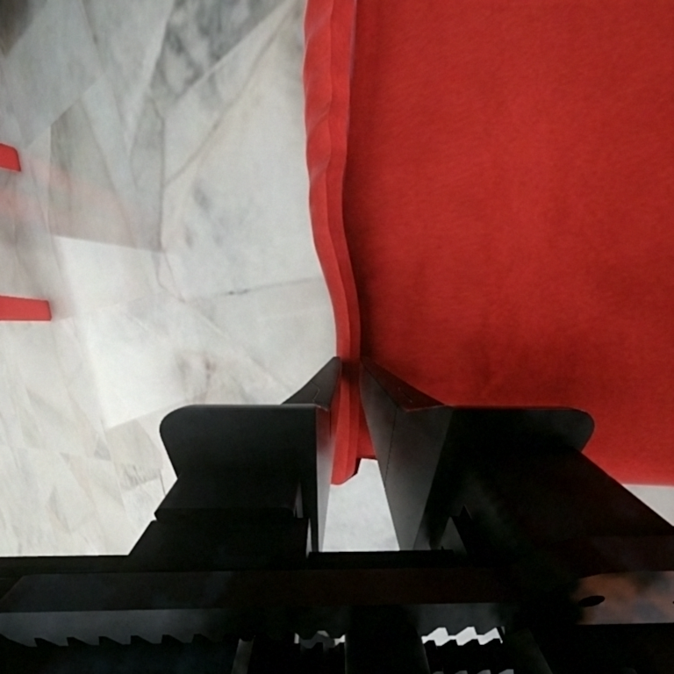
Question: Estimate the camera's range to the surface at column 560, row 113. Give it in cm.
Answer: 7.2 cm

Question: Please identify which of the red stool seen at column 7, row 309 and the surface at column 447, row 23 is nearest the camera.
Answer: the surface at column 447, row 23

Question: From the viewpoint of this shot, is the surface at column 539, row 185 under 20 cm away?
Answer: yes

